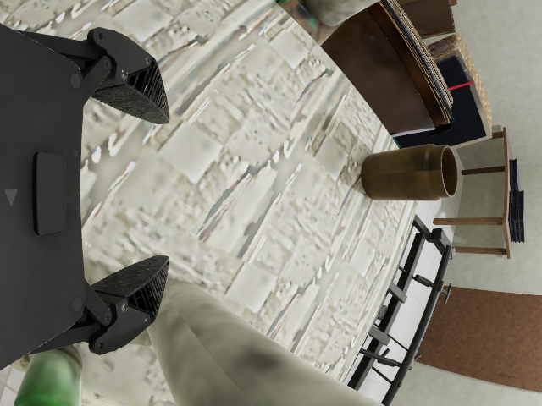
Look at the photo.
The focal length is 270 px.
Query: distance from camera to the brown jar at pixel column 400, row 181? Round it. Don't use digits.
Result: thirty-seven centimetres
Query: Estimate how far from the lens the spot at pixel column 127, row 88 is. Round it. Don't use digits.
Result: eleven centimetres
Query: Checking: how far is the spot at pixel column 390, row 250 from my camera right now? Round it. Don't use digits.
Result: fifty centimetres
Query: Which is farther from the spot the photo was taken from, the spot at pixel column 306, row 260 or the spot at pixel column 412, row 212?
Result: the spot at pixel column 412, row 212
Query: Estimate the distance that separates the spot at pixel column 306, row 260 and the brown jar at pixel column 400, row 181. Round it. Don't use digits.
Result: eighteen centimetres
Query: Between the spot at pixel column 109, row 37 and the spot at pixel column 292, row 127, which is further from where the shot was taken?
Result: the spot at pixel column 292, row 127
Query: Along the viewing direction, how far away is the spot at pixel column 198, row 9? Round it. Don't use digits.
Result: twenty-nine centimetres
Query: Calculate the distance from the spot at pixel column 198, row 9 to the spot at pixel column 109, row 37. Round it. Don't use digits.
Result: twenty-seven centimetres
